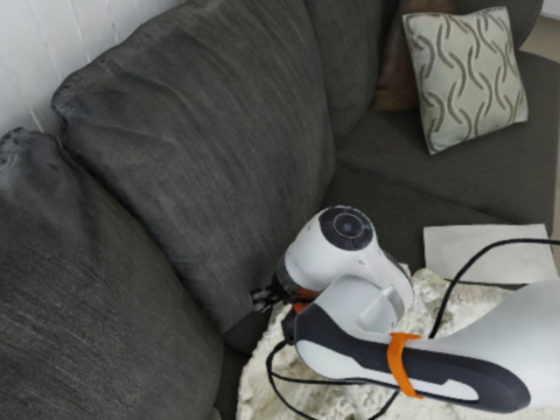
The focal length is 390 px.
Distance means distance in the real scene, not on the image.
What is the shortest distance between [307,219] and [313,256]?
371 millimetres

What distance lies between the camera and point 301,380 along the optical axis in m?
0.531

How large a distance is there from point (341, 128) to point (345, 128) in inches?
0.99

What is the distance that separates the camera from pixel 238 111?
636 mm

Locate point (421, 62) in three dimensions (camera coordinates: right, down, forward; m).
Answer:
(0.379, -0.398, 1.090)

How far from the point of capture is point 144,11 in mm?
811

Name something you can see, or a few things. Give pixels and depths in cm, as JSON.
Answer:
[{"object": "patterned pillow", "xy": [445, 65], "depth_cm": 108.6}]

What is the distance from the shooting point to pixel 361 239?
494 millimetres

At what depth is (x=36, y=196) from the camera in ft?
1.377

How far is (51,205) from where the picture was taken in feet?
1.399

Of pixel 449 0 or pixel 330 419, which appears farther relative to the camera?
pixel 449 0

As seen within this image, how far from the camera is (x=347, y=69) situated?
1.022m

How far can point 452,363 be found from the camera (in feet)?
1.206

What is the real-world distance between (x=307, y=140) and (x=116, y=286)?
1.558ft

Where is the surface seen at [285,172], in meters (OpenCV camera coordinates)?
(0.008, -0.071, 0.740)

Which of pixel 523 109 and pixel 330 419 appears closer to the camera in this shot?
pixel 330 419

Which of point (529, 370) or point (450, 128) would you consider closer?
point (529, 370)

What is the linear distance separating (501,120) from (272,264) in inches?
32.80
